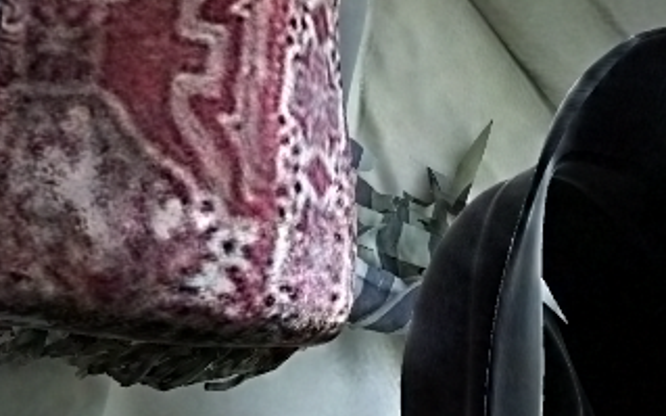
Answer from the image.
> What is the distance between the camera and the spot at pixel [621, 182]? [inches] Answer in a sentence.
It's 7.4 in away.
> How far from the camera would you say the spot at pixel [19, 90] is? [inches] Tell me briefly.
Estimated at 13.2 in.
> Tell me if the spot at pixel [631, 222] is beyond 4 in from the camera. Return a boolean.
True
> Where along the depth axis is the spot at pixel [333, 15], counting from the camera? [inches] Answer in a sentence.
That's 14.9 in.
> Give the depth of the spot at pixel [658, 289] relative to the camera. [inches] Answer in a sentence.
The depth is 9.0 in.
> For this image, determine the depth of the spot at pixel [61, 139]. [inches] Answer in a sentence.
Its depth is about 12.9 in.
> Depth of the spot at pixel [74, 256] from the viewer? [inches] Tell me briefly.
12.4 in from the camera.
